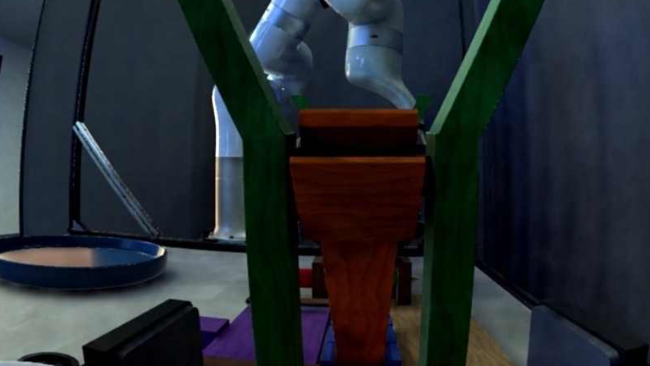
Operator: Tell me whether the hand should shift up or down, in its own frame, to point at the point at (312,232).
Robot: up
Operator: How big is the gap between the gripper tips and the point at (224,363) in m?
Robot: 0.117 m
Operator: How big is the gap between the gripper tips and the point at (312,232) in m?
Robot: 0.036 m
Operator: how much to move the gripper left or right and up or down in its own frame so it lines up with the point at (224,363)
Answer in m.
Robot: left by 0.069 m, down by 0.045 m
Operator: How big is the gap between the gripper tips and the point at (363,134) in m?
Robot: 0.059 m
